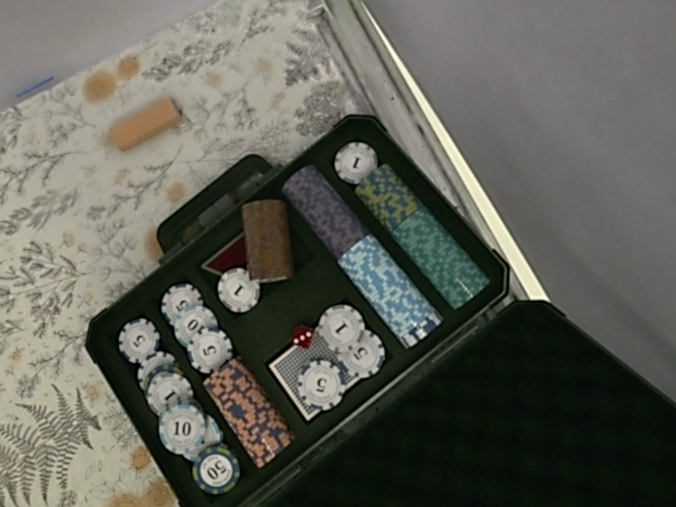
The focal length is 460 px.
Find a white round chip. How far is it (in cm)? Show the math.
Pixel: (131, 346)
Edges: (127, 324), (148, 356)
Apparent span = sqrt((148 - 127)^2 + (356 - 324)^2) = 38 px
Real span ≈ 3.7 cm
Depth = focal length * real span / apparent span = 460 * 3.7 / 38 = 44.8 cm
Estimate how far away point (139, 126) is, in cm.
49.6
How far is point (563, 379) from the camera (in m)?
0.326
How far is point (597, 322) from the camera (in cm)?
39.4
